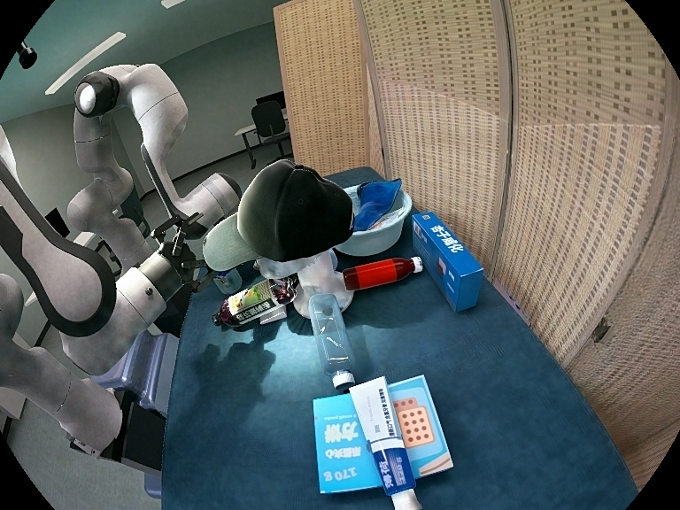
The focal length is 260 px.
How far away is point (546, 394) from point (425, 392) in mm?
213

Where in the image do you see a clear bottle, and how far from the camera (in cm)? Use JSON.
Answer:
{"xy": [331, 318], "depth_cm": 44.3}

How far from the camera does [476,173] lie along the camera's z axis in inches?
26.79

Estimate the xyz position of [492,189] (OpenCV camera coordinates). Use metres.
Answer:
(0.446, -0.192, 0.665)

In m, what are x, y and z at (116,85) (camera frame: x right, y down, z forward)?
(-0.444, -0.337, 0.309)

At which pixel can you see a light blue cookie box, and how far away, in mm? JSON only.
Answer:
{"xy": [343, 429], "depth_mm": 291}

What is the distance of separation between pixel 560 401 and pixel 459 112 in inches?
28.31

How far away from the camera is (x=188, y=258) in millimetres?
406

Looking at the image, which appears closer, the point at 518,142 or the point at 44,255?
the point at 44,255

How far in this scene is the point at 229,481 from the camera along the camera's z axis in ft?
0.911

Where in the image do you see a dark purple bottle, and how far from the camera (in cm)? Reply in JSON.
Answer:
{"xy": [242, 305], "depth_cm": 50.4}

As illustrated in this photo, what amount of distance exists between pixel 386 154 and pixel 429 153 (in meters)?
0.211

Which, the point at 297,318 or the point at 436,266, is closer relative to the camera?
the point at 436,266

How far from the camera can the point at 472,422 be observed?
0.966 ft

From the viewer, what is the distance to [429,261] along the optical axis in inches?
20.93

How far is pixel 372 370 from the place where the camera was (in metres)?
0.407

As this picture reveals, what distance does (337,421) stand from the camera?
0.989 feet

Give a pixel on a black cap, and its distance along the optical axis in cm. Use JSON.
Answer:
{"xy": [289, 195], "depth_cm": 35.7}

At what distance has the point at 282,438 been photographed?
0.335 meters

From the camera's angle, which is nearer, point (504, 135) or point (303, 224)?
point (303, 224)

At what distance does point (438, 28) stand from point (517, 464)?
941mm
